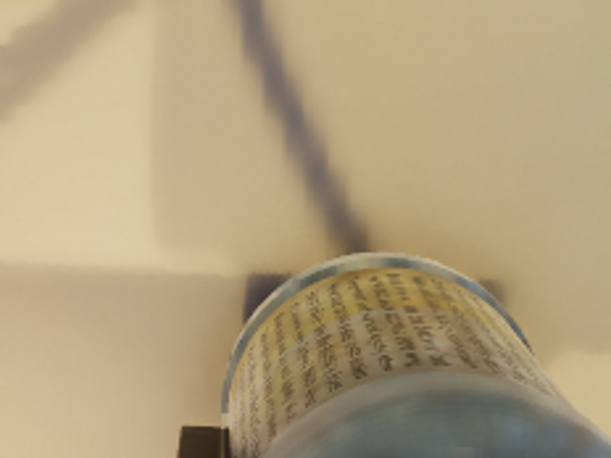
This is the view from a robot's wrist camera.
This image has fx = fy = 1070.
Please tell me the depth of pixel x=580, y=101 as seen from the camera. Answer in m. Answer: About 0.201 m.
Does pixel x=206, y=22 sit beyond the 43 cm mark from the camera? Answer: No.
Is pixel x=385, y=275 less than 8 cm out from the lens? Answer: No.
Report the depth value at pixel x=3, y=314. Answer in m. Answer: About 0.203 m.
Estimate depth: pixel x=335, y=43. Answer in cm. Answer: I'd say 19.6 cm.
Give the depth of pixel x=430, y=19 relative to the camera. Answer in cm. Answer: 19.6 cm, roughly.
